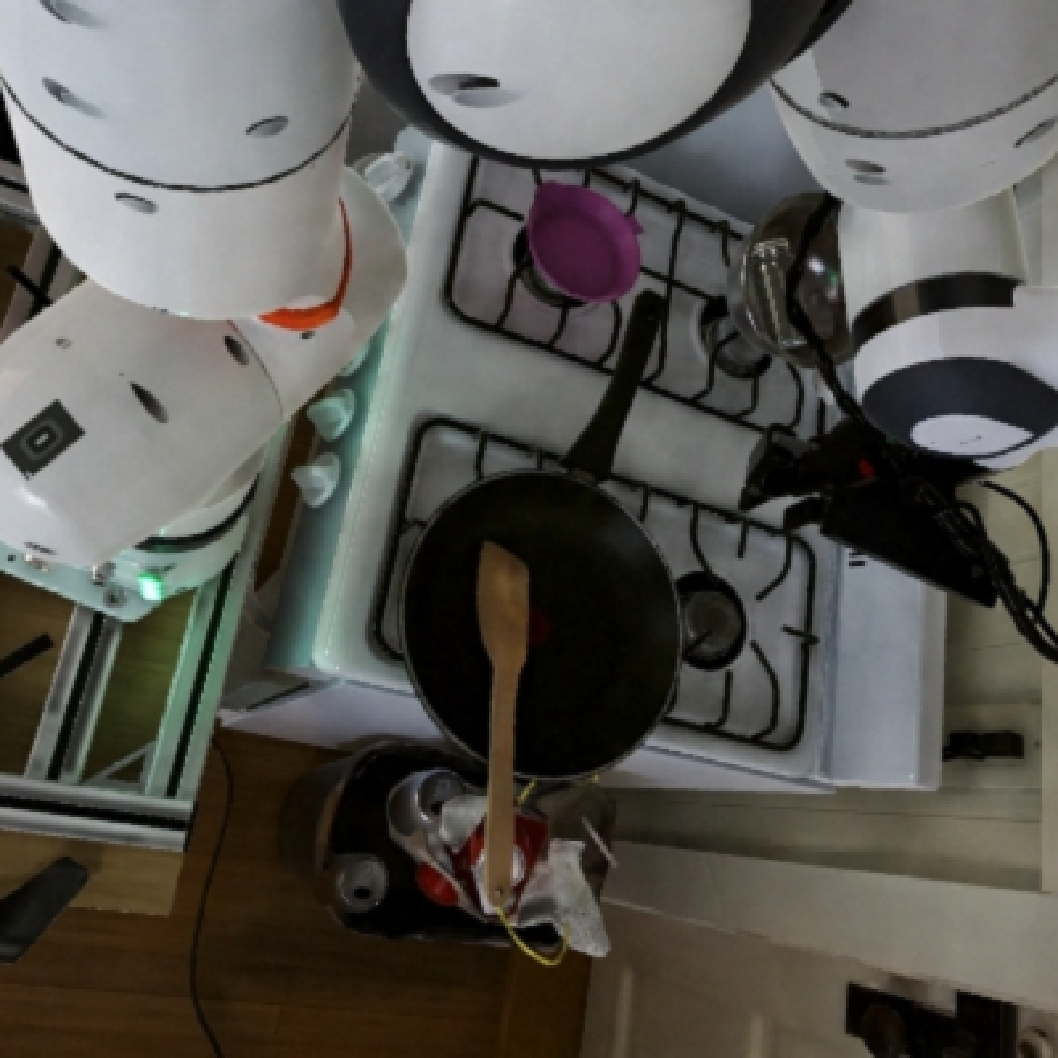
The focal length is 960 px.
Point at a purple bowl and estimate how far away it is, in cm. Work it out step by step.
Position in the image: (609, 265)
Edge pixels: (526, 227), (639, 259)
Apparent size = √((639 - 526)² + (259 - 227)²) = 117 px
Real size ≈ 12.0 cm
Distance = focal length × real size / apparent size = 960 × 12.0 / 117 = 98.5 cm
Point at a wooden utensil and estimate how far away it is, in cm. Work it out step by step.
Position in the image: (509, 646)
Edge pixels: (502, 548), (502, 903)
Apparent size = 903 - 548 = 355 px
Real size ≈ 29.5 cm
Distance = focal length × real size / apparent size = 960 × 29.5 / 355 = 79.8 cm
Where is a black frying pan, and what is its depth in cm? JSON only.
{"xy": [617, 607], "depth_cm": 89.1}
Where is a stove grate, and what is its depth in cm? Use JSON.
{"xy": [715, 226], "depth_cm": 108.9}
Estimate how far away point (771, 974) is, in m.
1.320
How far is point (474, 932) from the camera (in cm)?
124.5
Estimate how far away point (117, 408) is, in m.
0.408
